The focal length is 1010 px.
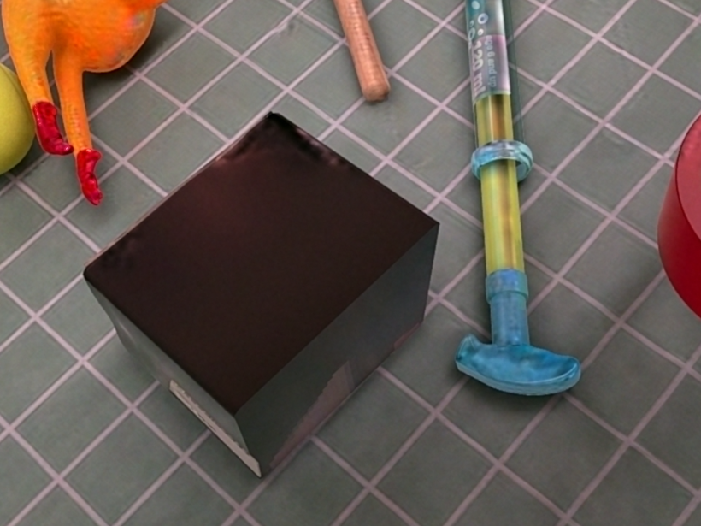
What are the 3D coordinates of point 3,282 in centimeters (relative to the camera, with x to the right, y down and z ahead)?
(-18.5, 1.0, 54.5)

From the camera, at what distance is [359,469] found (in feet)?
1.56

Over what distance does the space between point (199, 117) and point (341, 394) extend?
196 mm

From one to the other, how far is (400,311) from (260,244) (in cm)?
7.9

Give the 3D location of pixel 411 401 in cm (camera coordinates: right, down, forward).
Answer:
(3.0, 6.7, 48.8)

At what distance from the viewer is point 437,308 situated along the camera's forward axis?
510 mm

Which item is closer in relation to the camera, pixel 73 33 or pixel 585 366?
pixel 585 366

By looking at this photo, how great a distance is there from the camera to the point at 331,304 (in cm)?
41.1

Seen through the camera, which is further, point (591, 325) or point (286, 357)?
point (591, 325)

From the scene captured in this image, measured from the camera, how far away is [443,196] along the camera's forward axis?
0.54m

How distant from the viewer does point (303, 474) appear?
1.566 ft

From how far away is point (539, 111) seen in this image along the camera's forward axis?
562 mm

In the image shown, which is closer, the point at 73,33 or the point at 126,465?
the point at 126,465

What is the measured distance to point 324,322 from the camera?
0.41m

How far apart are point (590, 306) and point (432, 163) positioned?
11.8 cm

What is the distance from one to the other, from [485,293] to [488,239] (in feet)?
0.09

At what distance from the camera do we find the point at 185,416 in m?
0.50
